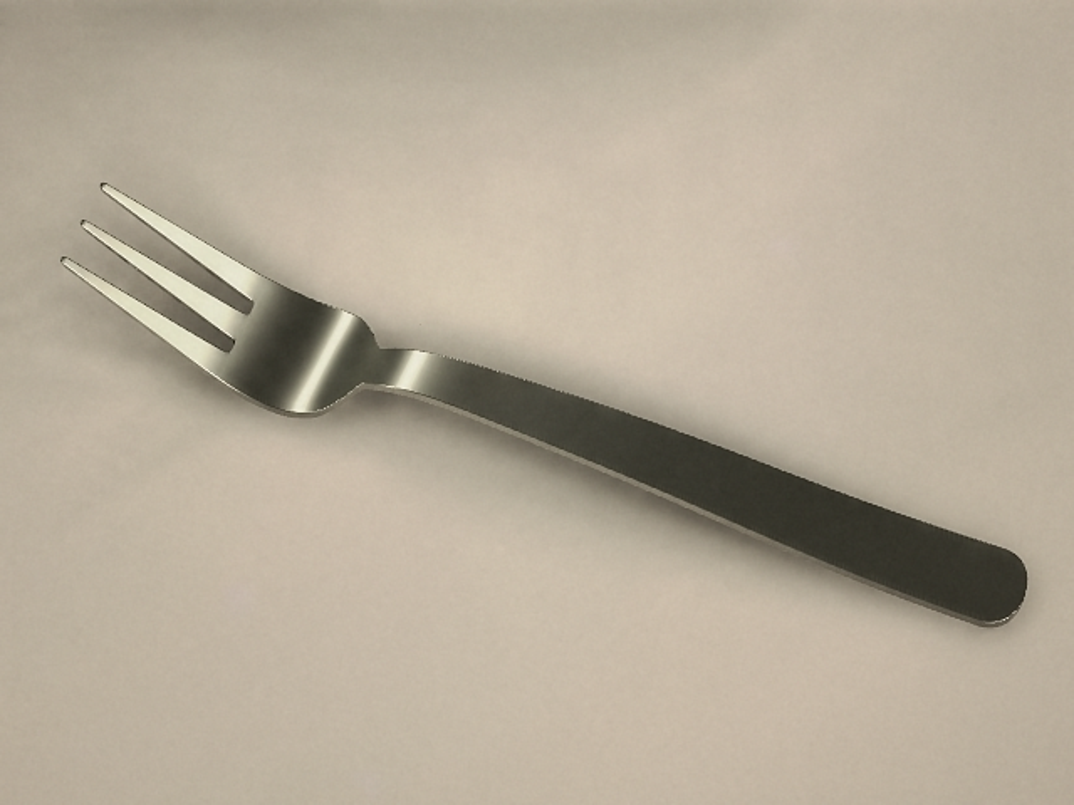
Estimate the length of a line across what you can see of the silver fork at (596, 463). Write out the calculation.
Real size ≈ 17.1 cm
Edges: (152, 283), (999, 627)
Size in pixels = sqrt((999 - 152)^2 + (627 - 283)^2) = 914 px
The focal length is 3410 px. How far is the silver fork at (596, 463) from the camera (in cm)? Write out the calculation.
Depth = focal length * real size / size in pixels = 3410 * 17.1 / 914 = 63.8 cm
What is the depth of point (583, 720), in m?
0.613
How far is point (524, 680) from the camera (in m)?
0.617
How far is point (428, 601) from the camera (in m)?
0.626
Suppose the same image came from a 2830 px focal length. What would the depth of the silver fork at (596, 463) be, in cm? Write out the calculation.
Depth = focal length * real size / size in pixels = 2830 * 17.1 / 914 = 52.9 cm
